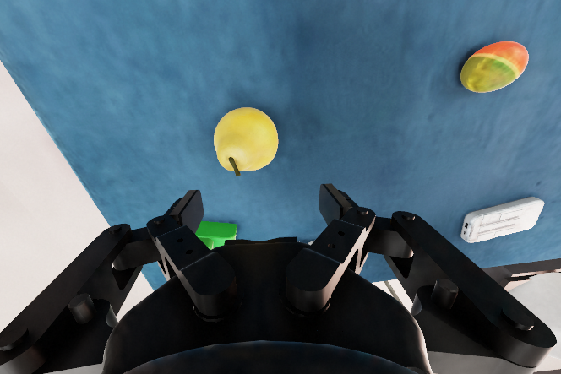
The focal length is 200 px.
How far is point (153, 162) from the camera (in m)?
0.280
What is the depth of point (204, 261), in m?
0.063
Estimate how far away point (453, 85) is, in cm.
24.6
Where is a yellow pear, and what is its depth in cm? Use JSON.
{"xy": [244, 151], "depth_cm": 18.8}
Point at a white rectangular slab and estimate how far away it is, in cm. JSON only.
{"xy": [484, 222], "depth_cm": 33.8}
